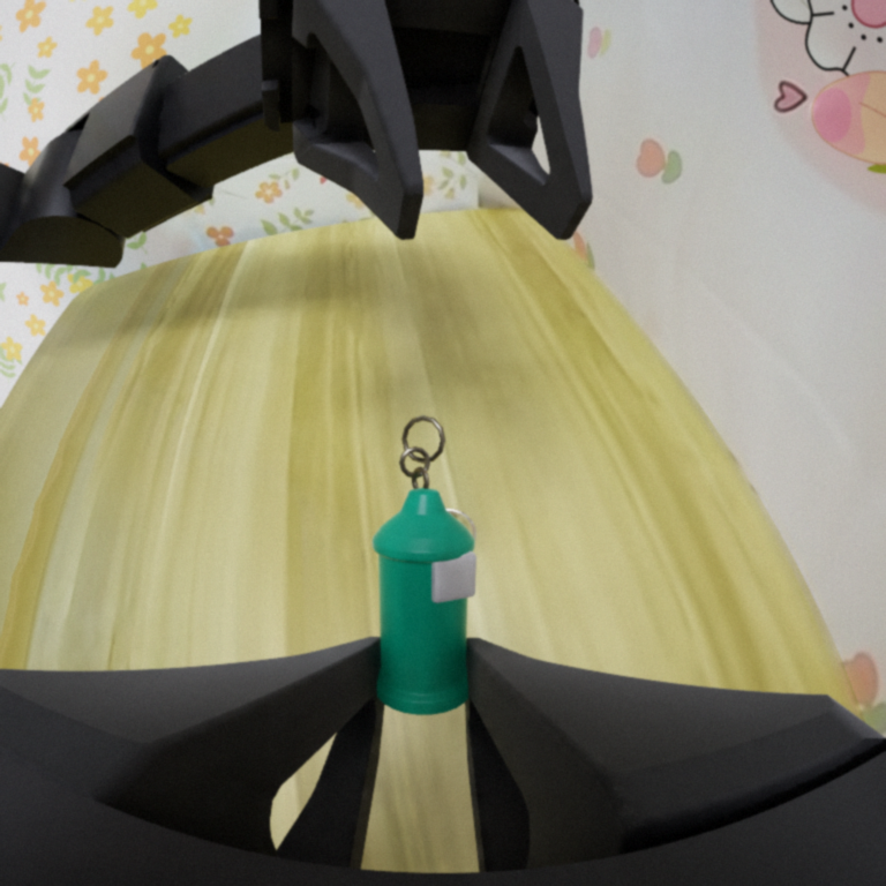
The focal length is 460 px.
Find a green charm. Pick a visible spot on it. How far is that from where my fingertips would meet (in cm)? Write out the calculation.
Where the fingertips would meet: at (424, 665), depth ≈ 8.8 cm
Green charm: at (413, 575), depth ≈ 7.1 cm
Ahead = object depth - fingertip depth = 7.1 - 8.8 = -1.7 cm
Right of the fingertips ≈ -0.1 cm
Down from the fingertips ≈ -2.5 cm
Distance = sqrt(ahead^2 + right^2 + down^2) = sqrt((-1.7)^2 + (-0.1)^2 + (-2.5)^2) = 3.0 cm
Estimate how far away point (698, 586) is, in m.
0.197
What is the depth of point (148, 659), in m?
0.175
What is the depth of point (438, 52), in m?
0.119
